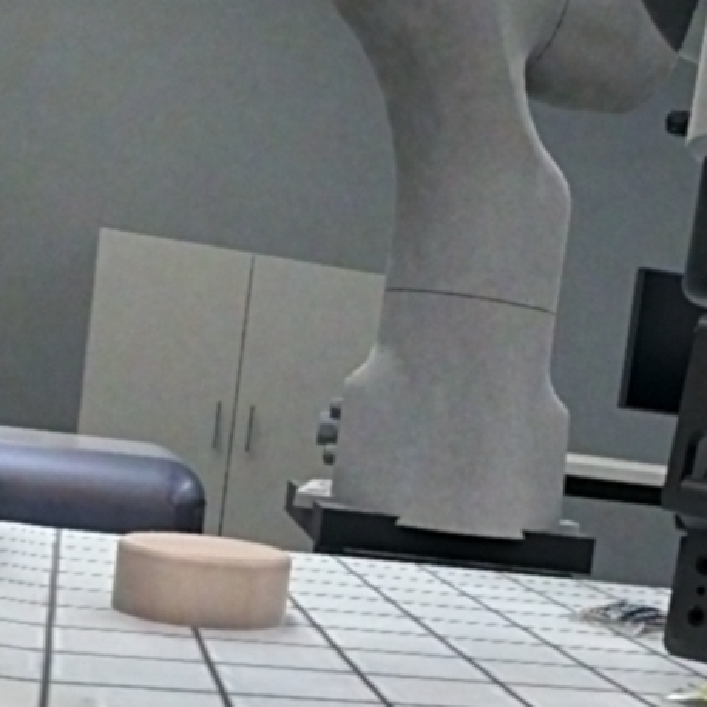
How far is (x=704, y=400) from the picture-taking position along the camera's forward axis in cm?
37.2

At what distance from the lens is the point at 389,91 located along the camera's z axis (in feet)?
2.640

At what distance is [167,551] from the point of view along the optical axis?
1.490ft

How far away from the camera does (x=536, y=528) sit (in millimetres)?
789

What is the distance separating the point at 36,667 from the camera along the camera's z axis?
364mm

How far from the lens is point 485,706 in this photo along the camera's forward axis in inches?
14.95

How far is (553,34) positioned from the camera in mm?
802

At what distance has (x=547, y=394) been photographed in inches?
31.96

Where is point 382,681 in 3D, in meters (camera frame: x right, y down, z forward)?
(0.009, 0.102, 0.398)

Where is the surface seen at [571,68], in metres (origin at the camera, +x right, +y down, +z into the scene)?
(0.136, -0.175, 0.824)

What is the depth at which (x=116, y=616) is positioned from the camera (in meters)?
0.454
